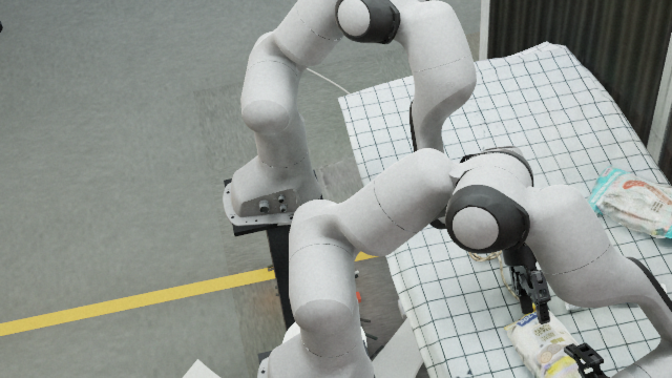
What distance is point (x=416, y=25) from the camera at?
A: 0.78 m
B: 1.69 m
B
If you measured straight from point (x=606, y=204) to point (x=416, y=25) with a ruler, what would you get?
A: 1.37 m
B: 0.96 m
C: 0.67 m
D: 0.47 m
C
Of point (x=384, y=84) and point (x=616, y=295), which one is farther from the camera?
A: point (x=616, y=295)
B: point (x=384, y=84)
B
